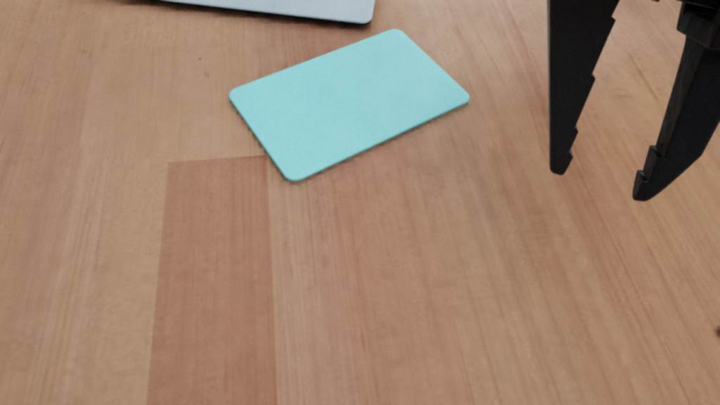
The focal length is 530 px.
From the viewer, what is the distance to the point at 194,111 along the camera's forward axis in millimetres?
269

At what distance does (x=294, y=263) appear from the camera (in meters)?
0.221

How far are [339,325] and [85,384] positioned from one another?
0.306 ft

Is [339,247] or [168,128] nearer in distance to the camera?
[339,247]

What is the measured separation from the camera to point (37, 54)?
288 millimetres

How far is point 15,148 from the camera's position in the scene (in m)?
0.250

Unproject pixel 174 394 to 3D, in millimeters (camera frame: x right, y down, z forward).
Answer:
(-66, 68, 189)

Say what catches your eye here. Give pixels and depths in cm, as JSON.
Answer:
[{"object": "light cyan rectangle", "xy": [398, 78], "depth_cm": 28.6}]

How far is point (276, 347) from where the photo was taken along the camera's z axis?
0.657 ft

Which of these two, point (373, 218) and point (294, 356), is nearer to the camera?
point (294, 356)

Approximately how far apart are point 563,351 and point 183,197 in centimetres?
17.2

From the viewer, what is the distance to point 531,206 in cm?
24.4

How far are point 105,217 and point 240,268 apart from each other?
0.213 feet

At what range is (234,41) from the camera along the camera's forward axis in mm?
302

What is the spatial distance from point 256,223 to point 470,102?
0.131 metres

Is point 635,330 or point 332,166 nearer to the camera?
point 635,330

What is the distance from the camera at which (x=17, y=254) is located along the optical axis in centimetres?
21.8

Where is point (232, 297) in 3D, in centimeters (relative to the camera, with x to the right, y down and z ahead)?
(-5.1, 3.8, 21.1)
